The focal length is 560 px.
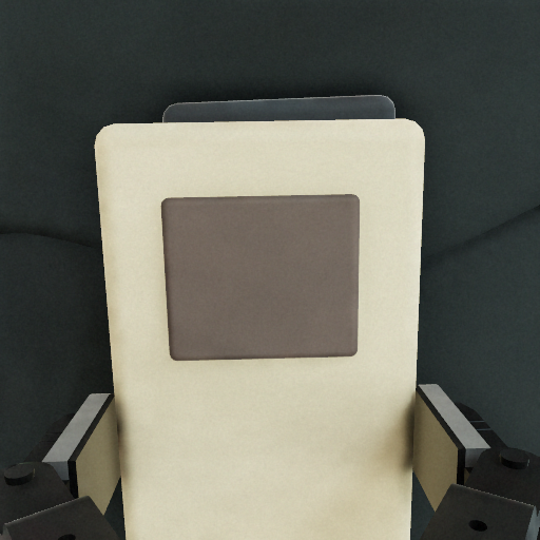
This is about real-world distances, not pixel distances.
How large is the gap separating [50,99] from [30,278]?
60 mm

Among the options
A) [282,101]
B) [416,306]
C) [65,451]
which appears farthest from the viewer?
[282,101]

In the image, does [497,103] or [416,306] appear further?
[497,103]

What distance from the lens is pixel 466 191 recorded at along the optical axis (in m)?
0.183

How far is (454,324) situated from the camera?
18.8 cm

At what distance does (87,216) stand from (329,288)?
95 mm

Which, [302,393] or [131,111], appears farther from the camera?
[131,111]

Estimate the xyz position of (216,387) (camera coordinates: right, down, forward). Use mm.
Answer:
(-13, 29, 137)

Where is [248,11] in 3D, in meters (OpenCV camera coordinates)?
(-0.007, -0.081, 0.175)

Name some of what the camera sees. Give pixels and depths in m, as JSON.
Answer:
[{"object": "beige rectangular slab", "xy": [248, 284], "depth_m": 0.131}]

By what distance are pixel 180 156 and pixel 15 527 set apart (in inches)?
3.12

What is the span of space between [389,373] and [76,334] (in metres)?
0.112

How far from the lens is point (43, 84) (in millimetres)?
177

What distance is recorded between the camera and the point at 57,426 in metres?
0.133

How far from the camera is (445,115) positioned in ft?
0.581

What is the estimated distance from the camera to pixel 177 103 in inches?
6.73

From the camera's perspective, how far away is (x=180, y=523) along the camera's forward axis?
14.5 cm

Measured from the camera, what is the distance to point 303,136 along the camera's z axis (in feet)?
0.412
